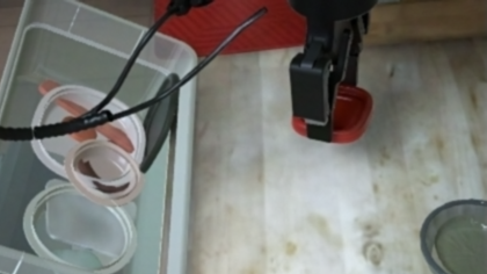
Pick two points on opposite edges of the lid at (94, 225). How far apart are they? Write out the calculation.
Real span ≈ 8.1 cm
Opposite edges: (46, 211), (125, 235)
Span in pixels = √((125 - 46)² + (235 - 211)²) = 83 px
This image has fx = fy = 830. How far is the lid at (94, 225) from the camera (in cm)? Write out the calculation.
Depth = focal length × real span / span in pixels = 830 × 8.1 / 83 = 81.0 cm
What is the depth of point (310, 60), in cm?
63.2
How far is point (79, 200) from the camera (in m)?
0.837
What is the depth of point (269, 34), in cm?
94.9
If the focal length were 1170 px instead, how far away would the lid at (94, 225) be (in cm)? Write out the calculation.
Depth = focal length × real span / span in pixels = 1170 × 8.1 / 83 = 114.2 cm
